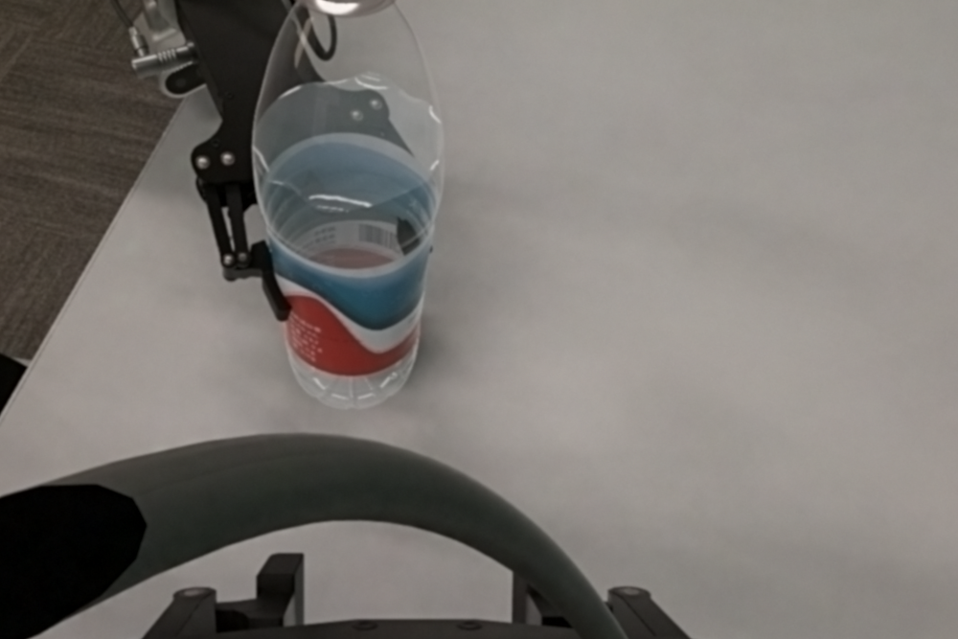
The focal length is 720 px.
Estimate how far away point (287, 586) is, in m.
0.148
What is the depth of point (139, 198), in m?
0.431
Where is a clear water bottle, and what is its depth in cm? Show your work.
Location: (350, 231)
Edges: (256, 185), (442, 185)
Size in the image = 442 − 256 = 186 px
Physical size ≈ 6.4 cm
Distance = focal length × physical size ÷ size in the image = 720 × 6.4 ÷ 186 = 24.8 cm
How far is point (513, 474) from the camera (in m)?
0.355
